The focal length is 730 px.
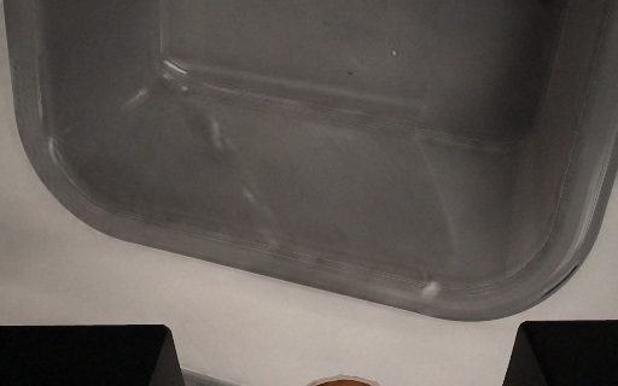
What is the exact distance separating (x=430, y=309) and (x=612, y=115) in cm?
7.7

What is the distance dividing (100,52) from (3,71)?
0.033 metres

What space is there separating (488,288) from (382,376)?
0.172ft

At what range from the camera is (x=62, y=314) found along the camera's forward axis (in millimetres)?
275

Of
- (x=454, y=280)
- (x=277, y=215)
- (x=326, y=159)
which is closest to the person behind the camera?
(x=454, y=280)

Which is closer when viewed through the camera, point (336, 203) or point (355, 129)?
point (336, 203)

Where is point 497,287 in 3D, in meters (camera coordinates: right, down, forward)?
(0.054, 0.027, 0.210)

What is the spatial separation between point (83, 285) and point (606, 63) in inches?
7.43

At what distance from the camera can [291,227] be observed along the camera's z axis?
236mm

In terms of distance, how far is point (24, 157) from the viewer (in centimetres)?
25.1

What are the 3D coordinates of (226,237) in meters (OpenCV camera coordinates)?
(-0.026, 0.014, 0.233)

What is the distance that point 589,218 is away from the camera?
0.635ft

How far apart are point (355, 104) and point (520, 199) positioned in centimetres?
7.4

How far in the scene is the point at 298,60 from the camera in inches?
10.83

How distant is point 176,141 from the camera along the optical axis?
0.881ft

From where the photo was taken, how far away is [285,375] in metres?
0.254

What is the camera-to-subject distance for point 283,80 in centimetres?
28.0

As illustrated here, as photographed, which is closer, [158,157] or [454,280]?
[454,280]

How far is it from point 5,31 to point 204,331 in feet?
0.390

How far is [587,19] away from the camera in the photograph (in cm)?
19.6

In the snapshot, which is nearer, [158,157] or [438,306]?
[438,306]

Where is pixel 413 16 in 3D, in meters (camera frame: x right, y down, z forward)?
(0.036, -0.062, 0.256)

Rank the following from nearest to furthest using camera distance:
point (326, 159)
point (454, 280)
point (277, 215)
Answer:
point (454, 280)
point (277, 215)
point (326, 159)
